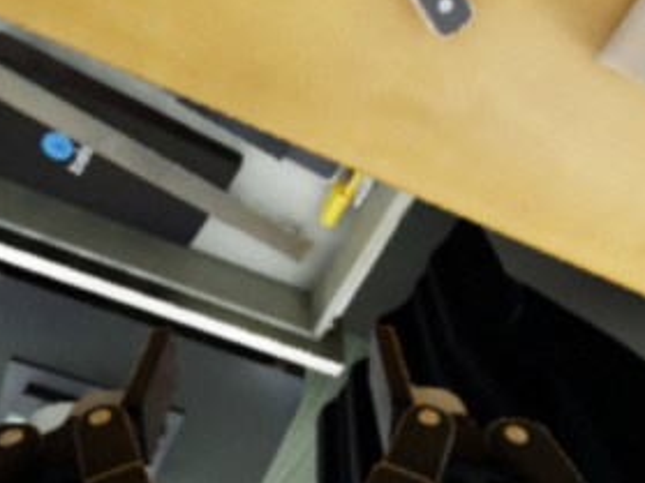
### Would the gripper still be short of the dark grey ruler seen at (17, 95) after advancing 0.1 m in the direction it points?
yes

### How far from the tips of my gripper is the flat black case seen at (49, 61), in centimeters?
It's 33.5 cm.

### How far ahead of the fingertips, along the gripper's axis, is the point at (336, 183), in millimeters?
Approximately 283 mm.

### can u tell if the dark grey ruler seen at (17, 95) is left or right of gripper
I'm going with left.

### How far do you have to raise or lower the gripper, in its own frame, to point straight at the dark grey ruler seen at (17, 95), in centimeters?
It's 4.5 cm up in the gripper's frame.

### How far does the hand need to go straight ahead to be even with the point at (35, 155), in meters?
0.260 m ahead.

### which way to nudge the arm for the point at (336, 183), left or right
From what I can see, right.

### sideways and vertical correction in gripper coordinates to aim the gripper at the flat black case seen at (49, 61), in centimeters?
The gripper should go 18.2 cm left and 6.7 cm up.

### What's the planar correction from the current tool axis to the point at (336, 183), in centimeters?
The in-plane displacement from the gripper axis to the point at (336, 183) amounts to 4.2 cm right and 3.5 cm down.

